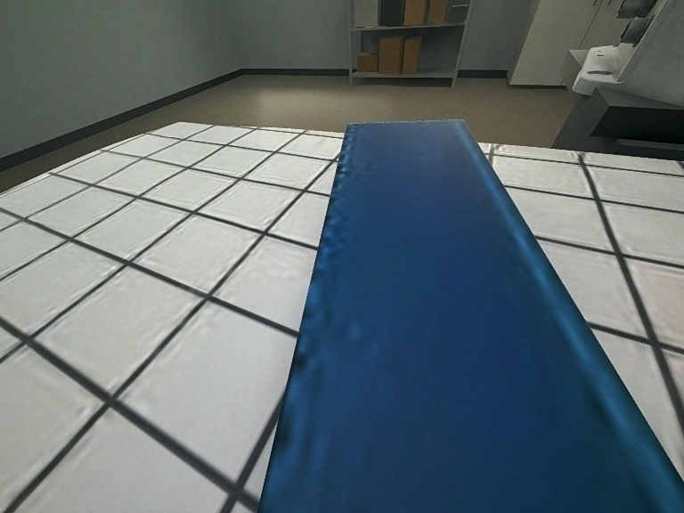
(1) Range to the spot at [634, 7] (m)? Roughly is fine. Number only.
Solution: 0.19
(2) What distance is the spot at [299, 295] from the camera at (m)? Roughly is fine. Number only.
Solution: 0.09
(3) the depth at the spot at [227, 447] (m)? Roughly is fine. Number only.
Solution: 0.06
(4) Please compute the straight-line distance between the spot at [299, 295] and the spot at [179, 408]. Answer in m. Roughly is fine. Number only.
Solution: 0.05
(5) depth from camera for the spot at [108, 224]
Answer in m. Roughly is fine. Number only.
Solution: 0.13
